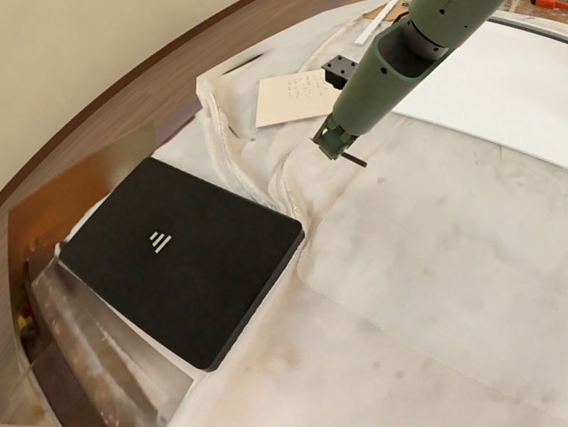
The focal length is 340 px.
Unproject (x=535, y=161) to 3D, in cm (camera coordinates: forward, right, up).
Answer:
(38.9, 36.0, 7.2)

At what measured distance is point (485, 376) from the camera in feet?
0.870

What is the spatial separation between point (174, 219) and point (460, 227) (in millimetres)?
365

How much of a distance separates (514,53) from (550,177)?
1.156 feet

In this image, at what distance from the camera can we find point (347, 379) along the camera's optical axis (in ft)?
1.000

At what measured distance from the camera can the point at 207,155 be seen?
0.557 metres

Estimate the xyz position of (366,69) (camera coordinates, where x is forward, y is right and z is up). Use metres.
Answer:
(0.211, 0.056, 0.098)

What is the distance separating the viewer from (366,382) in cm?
29.8

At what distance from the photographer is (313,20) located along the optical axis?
2.662 feet

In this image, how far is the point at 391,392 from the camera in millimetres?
286

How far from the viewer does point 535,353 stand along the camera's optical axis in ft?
0.850

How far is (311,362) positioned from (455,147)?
35.0cm

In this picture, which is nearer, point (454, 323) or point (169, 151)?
point (454, 323)

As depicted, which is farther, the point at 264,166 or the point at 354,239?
the point at 264,166

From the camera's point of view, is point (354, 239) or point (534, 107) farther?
point (534, 107)

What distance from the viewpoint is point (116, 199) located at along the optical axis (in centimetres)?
49.9

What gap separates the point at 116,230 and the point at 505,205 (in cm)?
53.5
